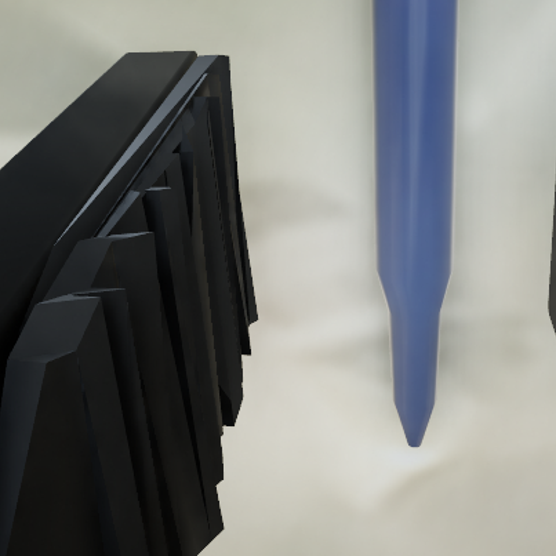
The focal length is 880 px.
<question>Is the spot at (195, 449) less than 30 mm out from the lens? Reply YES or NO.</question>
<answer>NO</answer>
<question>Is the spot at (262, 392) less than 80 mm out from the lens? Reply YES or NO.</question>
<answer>NO</answer>
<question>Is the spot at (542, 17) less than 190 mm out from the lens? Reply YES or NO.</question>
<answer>YES</answer>
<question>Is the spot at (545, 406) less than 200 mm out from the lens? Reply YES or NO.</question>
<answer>YES</answer>
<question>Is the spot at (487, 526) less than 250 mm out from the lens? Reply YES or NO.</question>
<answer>YES</answer>
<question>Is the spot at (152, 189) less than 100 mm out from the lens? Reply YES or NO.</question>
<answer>YES</answer>
